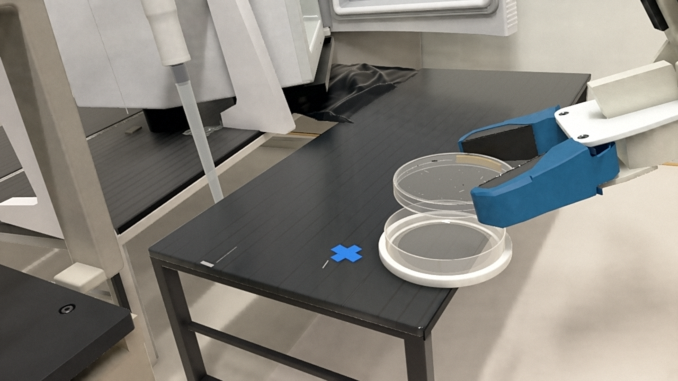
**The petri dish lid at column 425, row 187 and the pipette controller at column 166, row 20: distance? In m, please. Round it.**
0.28

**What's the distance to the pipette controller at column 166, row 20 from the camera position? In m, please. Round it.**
0.51

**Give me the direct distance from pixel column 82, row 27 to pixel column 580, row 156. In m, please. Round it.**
0.57

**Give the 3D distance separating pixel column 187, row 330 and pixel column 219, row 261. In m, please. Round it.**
0.10

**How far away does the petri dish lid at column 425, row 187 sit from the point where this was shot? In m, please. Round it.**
0.41

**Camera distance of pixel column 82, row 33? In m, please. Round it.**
0.67

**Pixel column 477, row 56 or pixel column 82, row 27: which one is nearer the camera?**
pixel column 82, row 27

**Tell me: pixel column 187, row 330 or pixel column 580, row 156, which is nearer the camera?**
pixel column 580, row 156

